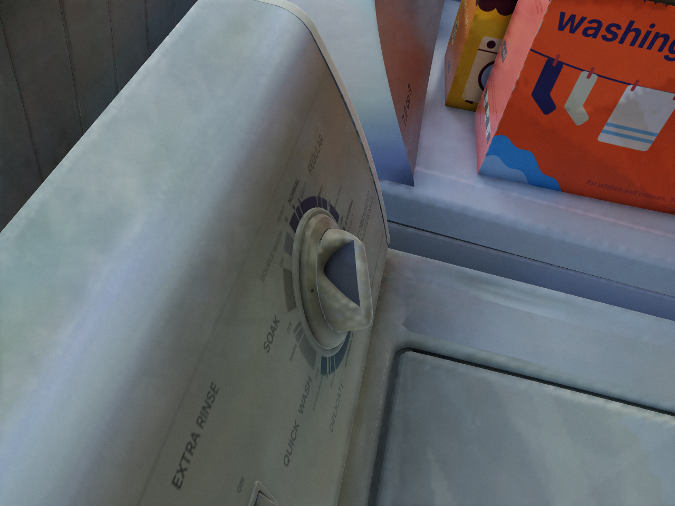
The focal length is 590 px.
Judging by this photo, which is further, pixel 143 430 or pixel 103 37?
pixel 103 37

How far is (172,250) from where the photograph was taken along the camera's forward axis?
0.20m

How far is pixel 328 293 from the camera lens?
281mm

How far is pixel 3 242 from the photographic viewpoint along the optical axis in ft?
0.63

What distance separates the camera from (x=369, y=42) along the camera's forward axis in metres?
0.46

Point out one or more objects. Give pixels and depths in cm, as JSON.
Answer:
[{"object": "large washer dial", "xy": [333, 274], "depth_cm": 29.0}]

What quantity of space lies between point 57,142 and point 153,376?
44.6 centimetres

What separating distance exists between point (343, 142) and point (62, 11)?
1.036 feet

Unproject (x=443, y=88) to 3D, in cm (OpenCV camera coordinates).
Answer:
(11.6, -18.1, 65.1)

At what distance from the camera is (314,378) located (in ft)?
0.93

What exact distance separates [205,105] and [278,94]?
0.146 ft

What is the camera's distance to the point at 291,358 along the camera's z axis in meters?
0.26

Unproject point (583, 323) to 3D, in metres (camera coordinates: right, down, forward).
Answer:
(0.187, 0.054, 0.451)

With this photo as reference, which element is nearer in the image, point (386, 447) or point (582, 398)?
point (386, 447)

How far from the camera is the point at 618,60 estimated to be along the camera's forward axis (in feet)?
1.50

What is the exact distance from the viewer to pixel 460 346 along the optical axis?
1.372 ft

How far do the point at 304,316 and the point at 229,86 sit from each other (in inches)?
4.34

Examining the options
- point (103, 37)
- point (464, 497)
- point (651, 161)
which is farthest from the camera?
point (103, 37)
